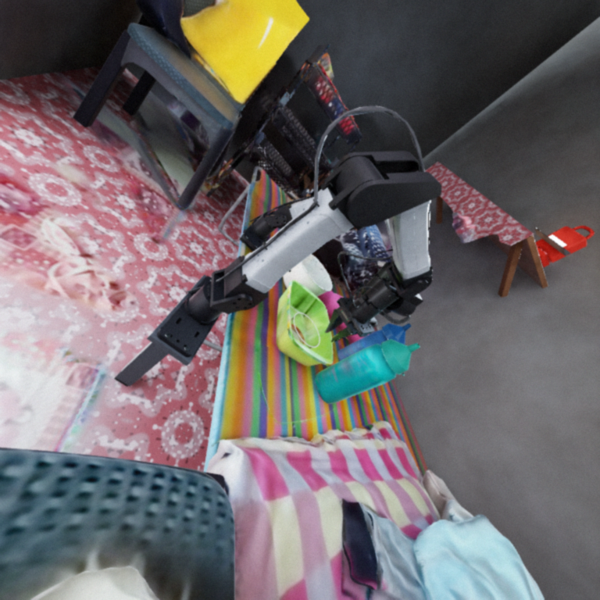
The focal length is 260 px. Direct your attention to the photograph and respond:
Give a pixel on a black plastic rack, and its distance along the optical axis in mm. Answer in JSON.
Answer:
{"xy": [316, 86], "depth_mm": 1146}

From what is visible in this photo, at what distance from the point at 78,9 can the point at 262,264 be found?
140.9 centimetres

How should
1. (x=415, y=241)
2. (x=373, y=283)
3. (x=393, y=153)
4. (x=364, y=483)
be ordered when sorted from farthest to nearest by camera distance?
(x=373, y=283) → (x=364, y=483) → (x=415, y=241) → (x=393, y=153)

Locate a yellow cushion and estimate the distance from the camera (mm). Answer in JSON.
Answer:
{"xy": [224, 30], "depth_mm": 1053}

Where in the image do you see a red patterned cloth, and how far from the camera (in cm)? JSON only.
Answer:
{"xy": [469, 214], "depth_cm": 103.9}

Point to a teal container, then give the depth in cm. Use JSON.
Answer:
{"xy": [369, 366], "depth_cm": 61.9}

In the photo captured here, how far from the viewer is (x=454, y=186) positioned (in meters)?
1.176

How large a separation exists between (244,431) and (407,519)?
0.452 meters

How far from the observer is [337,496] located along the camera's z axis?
47.4cm

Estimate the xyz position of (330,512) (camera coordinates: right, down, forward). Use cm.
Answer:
(5.1, 36.3, 43.8)

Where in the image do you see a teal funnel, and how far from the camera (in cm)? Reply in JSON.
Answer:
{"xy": [396, 355], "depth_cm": 59.6}

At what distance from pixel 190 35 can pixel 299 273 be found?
3.687 feet

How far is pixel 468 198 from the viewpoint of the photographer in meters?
1.086

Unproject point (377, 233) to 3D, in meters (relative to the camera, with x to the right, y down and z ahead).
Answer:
(0.442, -0.376, 1.460)

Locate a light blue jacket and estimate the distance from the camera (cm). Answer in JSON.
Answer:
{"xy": [458, 559], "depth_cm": 46.5}

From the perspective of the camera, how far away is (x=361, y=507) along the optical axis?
19.01 inches

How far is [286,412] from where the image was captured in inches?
22.73

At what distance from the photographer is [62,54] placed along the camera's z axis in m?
1.042

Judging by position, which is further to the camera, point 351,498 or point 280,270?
point 351,498

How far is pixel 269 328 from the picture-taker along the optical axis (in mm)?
693

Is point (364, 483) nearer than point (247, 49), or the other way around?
point (364, 483)

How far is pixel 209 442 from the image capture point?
42.6cm

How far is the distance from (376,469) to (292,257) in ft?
2.000
